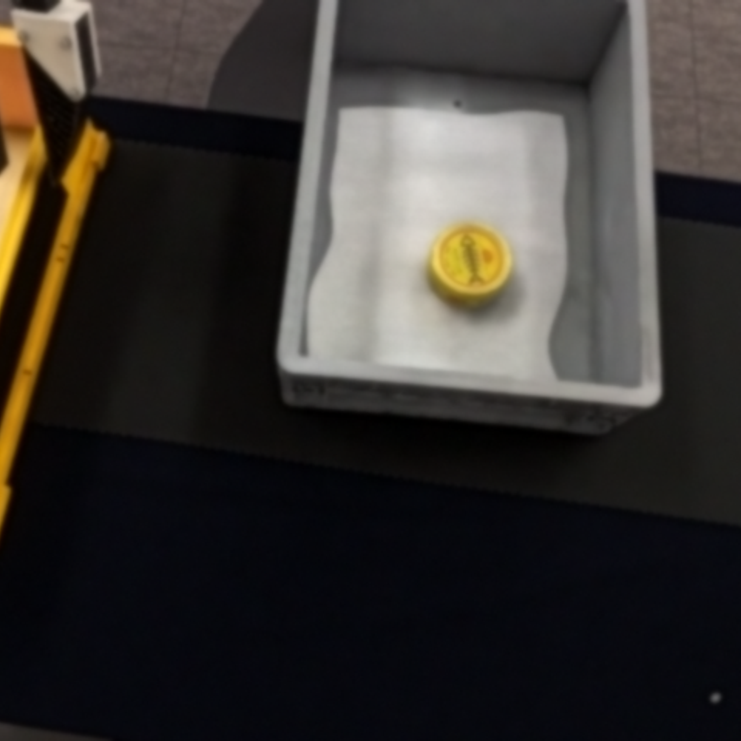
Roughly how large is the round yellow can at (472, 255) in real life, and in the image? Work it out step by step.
Actual size: about 7.9 cm
Edges: (448, 303), (487, 226)
Apparent size = sqrt((487 - 448)^2 + (303 - 226)^2) = 86 px
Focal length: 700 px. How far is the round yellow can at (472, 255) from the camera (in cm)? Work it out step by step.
Distance = focal length * actual size / apparent size = 700 * 7.9 / 86 = 64.3 cm
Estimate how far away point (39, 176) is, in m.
0.57
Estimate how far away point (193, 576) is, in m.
0.60
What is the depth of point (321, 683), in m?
0.58
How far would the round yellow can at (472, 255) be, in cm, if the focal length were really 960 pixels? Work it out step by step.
Distance = focal length * actual size / apparent size = 960 * 7.9 / 86 = 88.2 cm
